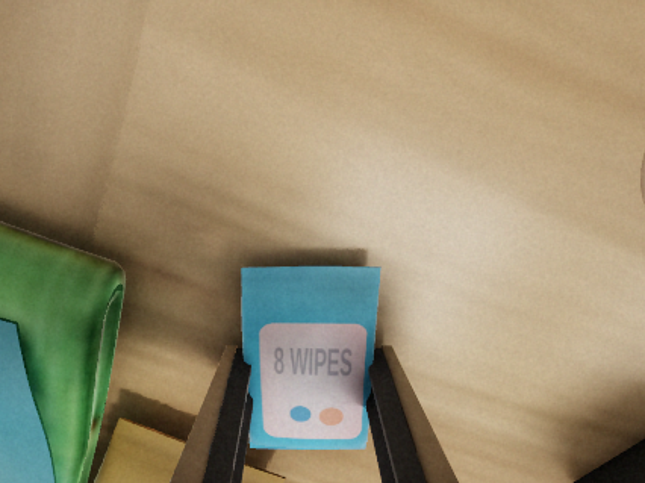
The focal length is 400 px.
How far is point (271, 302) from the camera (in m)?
0.149
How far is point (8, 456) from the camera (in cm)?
16.3
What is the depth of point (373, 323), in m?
0.152
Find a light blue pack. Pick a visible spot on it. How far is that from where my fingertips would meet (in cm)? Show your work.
Where the fingertips would meet: at (308, 364), depth ≈ 17.6 cm
Light blue pack: at (314, 312), depth ≈ 14.8 cm
Ahead = object depth - fingertip depth = 14.8 - 17.6 = -2.8 cm
Right of the fingertips ≈ 0.1 cm
Down from the fingertips ≈ -2.5 cm
Total distance = √(ahead² + right² + down²) = √((-2.8)² + 0.1² + (-2.5)²) = 3.8 cm
